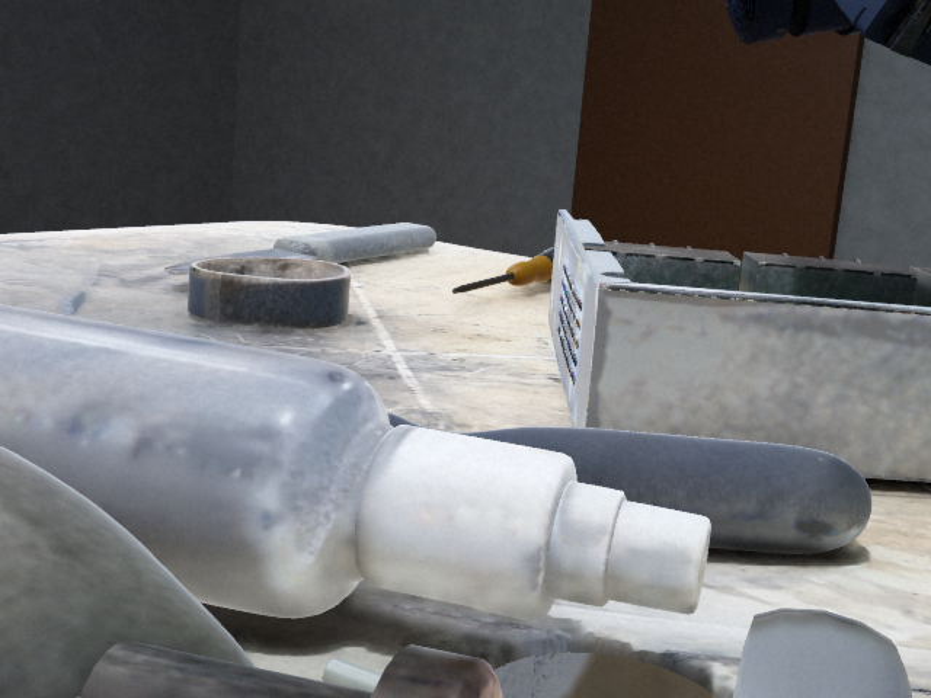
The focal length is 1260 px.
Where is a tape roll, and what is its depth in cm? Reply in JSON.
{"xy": [280, 300], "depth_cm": 42.0}
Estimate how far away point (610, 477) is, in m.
0.248
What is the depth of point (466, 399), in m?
0.363
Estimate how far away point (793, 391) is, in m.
0.306
